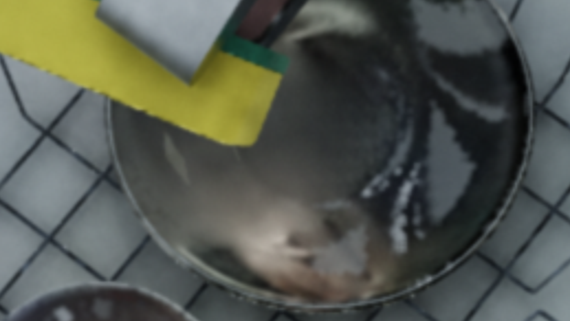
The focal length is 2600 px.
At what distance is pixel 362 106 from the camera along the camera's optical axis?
97.2 centimetres

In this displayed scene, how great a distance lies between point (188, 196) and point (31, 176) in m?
0.063

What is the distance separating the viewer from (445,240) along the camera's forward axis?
940mm

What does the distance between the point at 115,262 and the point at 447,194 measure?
125 mm

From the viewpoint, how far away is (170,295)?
955mm

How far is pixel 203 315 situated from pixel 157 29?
0.849ft

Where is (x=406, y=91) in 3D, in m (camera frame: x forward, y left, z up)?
(0.973, -0.045, 0.026)

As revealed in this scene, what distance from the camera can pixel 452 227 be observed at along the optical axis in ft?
3.093

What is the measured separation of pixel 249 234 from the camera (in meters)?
0.946

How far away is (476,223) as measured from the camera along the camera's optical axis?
94.0cm

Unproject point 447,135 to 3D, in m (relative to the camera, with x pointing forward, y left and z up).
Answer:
(0.964, -0.060, 0.009)

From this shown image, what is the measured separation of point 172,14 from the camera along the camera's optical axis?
2.322 feet

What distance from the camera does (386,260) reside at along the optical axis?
940mm

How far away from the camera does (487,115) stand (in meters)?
0.962

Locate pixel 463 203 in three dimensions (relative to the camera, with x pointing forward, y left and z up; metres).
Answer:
(0.948, -0.065, -0.016)

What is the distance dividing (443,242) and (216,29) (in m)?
0.255

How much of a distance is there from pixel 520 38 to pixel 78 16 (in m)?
0.306
